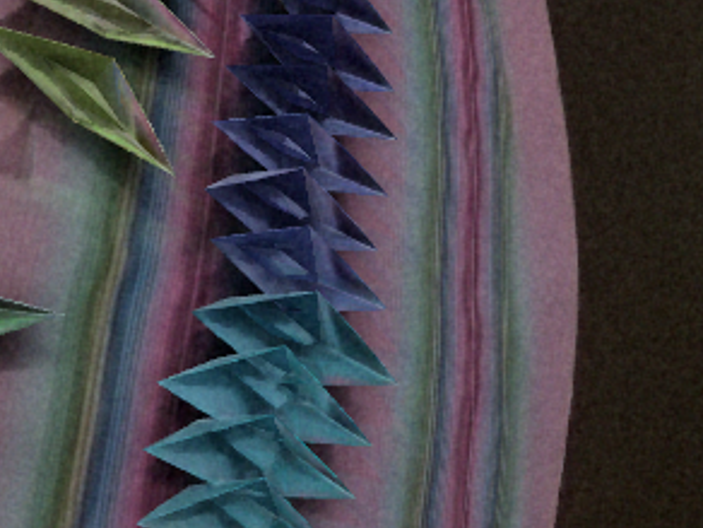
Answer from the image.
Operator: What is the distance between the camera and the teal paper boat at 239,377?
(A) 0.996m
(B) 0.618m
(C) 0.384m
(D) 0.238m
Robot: (D) 0.238m
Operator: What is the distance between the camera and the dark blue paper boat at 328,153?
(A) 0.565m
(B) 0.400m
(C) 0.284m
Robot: (C) 0.284m
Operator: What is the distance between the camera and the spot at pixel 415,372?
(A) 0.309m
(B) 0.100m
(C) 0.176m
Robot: (A) 0.309m
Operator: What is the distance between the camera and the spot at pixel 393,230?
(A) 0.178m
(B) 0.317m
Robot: (B) 0.317m
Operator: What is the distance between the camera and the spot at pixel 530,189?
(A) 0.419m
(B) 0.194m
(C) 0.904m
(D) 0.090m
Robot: (A) 0.419m
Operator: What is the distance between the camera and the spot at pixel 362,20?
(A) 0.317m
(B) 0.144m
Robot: (A) 0.317m
